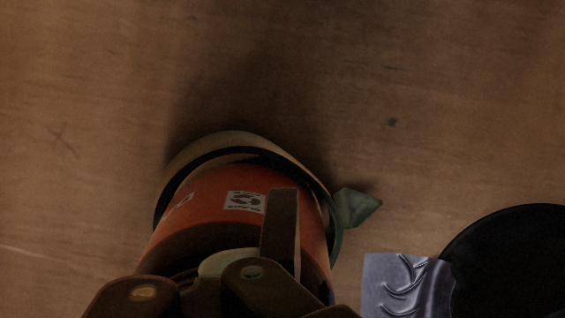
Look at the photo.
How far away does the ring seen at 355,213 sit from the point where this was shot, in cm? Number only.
29.1
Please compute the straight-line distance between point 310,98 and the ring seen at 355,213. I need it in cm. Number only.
5.5
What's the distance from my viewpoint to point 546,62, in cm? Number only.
28.9
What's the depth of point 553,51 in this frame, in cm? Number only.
28.8
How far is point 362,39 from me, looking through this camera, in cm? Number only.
28.7
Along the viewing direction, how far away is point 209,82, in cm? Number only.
29.3
